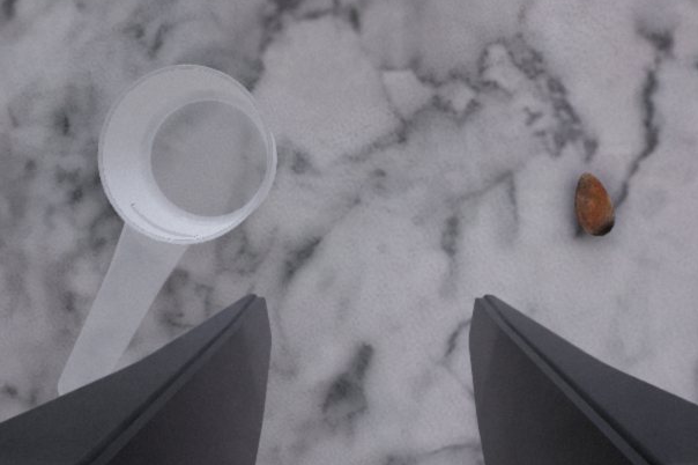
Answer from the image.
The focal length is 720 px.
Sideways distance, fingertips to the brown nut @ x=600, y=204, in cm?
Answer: Right by 7.8 centimetres
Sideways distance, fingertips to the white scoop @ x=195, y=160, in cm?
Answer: Left by 5.7 centimetres
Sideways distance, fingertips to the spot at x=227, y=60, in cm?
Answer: Left by 4.7 centimetres
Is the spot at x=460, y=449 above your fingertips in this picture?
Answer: Nope
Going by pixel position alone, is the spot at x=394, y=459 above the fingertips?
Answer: Nope
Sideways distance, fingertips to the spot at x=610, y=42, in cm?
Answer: Right by 8.3 centimetres
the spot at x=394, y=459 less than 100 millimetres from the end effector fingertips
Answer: Nope
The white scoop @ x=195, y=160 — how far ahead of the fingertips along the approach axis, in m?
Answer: 0.112 metres
